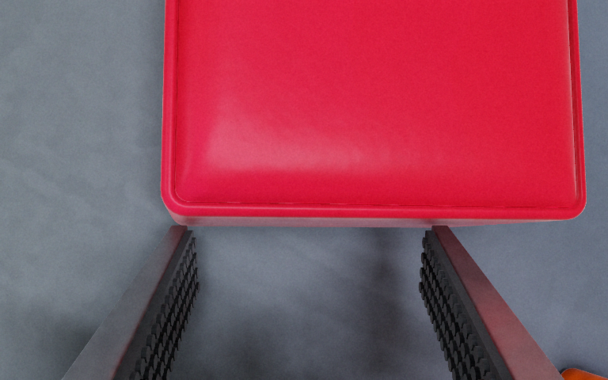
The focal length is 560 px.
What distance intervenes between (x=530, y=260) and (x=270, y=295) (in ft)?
0.333

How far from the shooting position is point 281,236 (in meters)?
0.194

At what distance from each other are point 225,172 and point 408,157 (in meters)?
0.041

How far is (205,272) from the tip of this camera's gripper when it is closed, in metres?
0.042

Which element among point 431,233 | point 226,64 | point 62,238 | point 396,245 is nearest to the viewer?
point 226,64

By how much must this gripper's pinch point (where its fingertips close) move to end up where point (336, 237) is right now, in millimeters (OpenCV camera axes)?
(10, -2, 32)

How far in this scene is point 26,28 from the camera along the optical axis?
0.600 feet

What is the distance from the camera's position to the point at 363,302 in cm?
19.8

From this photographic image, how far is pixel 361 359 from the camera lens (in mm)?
196

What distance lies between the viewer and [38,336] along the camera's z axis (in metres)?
0.175

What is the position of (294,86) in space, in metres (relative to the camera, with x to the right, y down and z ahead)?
(-0.002, -0.022, 0.120)

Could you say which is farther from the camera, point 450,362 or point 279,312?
point 279,312

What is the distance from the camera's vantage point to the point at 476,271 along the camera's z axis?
0.133m

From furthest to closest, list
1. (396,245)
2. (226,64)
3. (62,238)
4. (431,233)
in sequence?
(396,245) → (62,238) → (431,233) → (226,64)

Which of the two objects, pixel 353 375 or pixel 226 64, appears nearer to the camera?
pixel 226 64

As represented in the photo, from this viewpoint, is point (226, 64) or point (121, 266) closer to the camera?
point (226, 64)

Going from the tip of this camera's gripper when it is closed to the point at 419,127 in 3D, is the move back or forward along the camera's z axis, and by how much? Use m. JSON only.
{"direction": "back", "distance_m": 0.042}

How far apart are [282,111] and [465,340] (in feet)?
0.207

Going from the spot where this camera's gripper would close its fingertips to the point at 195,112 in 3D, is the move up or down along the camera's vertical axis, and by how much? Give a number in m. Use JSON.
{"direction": "up", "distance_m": 0.035}

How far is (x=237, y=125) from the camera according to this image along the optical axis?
11.7 centimetres

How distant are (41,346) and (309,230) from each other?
0.094 m

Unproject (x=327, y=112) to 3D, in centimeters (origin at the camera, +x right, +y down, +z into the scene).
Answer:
(0.5, -1.7, 12.1)

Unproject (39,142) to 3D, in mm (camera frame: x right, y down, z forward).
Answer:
(-86, -16, 181)

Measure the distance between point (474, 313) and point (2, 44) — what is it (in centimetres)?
16.6

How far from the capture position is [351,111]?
0.122m

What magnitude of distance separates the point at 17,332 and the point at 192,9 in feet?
0.391

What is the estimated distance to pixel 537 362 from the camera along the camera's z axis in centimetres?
10.1
